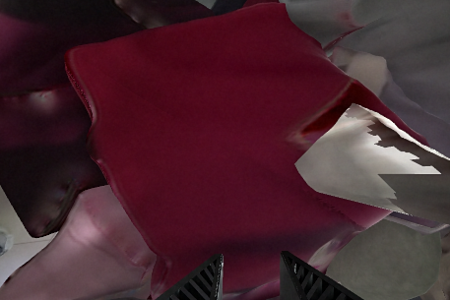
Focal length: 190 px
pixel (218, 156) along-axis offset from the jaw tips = 1.6 cm
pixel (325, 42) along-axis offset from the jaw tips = 2.9 cm
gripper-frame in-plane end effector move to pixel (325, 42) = right 4.3 cm and up 10.8 cm
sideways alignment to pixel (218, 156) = left 1.4 cm
